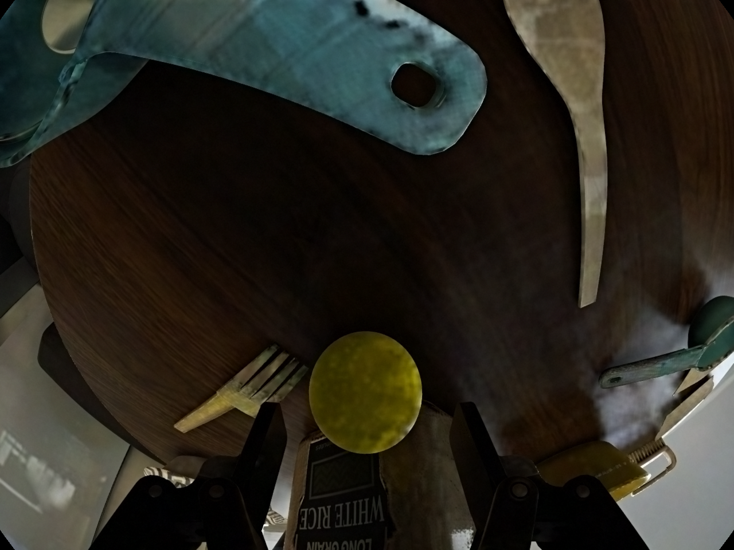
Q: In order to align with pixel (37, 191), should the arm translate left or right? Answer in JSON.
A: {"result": "left"}
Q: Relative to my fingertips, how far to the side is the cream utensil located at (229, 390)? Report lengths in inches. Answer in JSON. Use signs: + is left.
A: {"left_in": 2.7}
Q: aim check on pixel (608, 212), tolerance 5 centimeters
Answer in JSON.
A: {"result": false}
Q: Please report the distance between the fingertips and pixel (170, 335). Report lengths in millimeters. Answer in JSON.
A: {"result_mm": 108}
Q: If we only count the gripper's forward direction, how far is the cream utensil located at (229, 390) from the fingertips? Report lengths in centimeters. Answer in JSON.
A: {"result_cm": 2.1}
